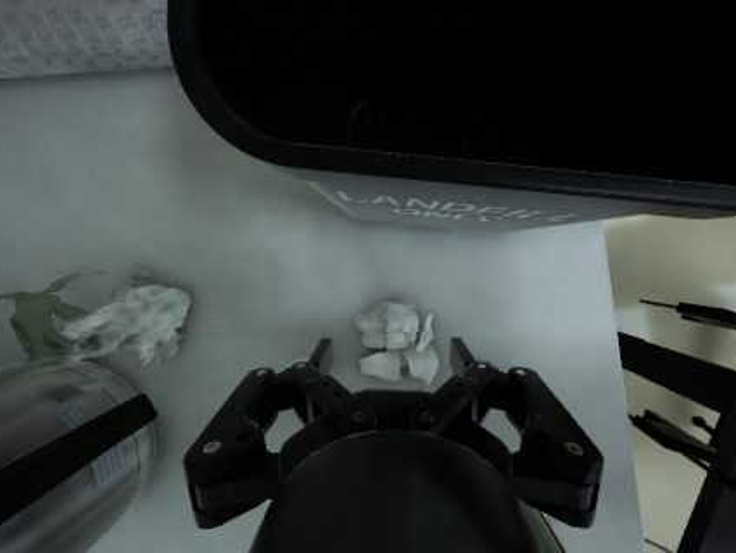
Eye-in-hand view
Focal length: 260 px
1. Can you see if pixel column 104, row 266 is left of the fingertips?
yes
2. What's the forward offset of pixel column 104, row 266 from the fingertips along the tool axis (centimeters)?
approx. 4.2 cm
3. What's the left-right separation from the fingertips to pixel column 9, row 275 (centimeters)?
34.2 cm left
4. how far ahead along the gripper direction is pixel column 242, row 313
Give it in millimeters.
approx. 37 mm
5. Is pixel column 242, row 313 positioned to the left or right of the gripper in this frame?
left
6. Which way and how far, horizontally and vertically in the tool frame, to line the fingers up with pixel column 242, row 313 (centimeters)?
13.4 cm left; 1.1 cm up
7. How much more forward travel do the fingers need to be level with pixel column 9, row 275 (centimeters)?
approx. 4.2 cm
